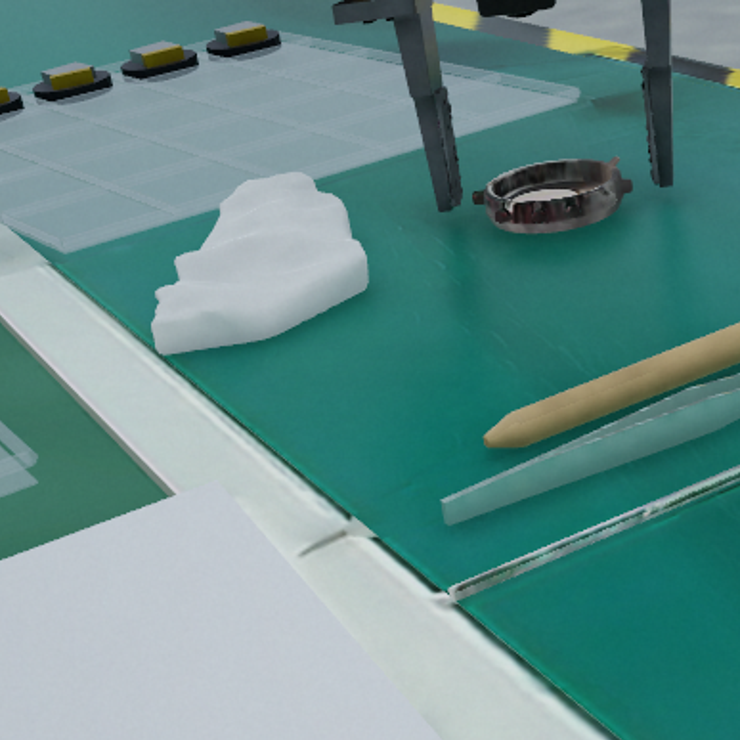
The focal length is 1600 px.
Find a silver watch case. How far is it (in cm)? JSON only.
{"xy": [522, 203], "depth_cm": 53.2}
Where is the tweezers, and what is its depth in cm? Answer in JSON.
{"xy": [674, 417], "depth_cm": 38.4}
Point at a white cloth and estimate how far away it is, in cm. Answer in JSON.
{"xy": [247, 268], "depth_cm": 52.4}
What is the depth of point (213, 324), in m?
0.483
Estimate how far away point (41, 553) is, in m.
0.373
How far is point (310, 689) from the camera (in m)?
0.308
